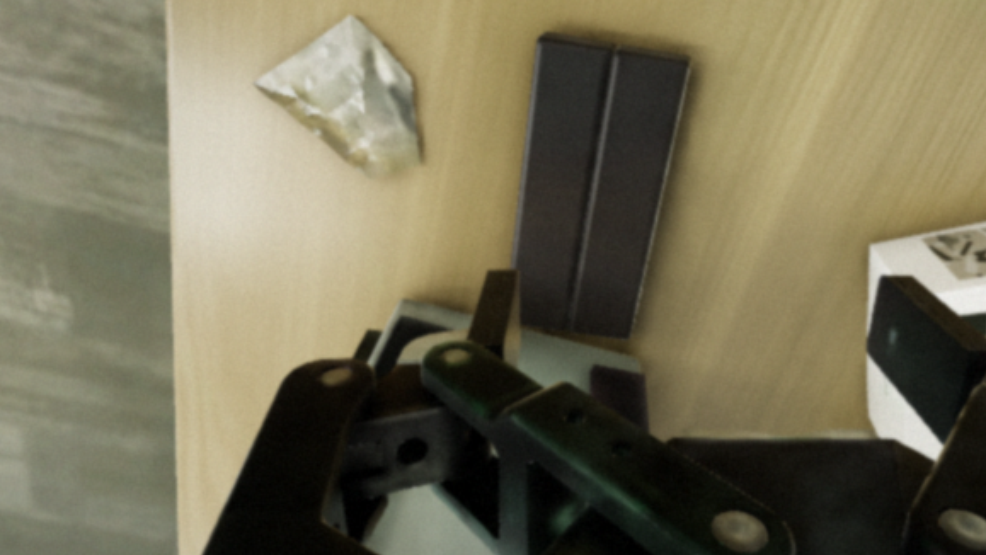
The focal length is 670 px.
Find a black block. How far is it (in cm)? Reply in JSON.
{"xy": [586, 225], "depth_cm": 32.2}
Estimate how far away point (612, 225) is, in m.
0.321
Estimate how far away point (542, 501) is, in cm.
9.7
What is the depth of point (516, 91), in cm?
30.8
